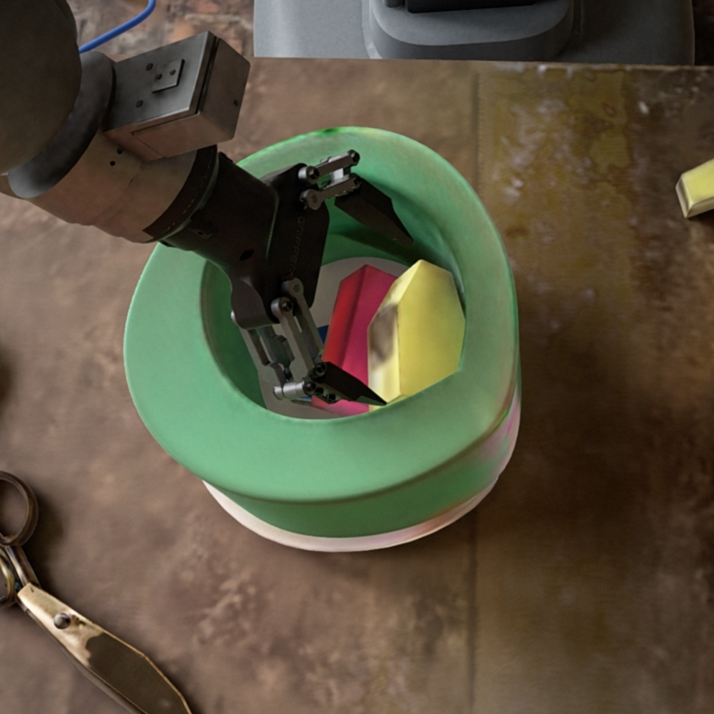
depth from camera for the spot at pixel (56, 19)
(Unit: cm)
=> 49.4 centimetres
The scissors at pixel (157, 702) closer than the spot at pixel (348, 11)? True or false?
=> true
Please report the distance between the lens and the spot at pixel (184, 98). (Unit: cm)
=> 48.7 centimetres
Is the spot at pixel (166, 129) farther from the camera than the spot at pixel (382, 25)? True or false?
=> false
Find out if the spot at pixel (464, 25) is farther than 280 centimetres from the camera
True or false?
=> false
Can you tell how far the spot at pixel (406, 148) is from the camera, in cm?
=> 70.5 centimetres
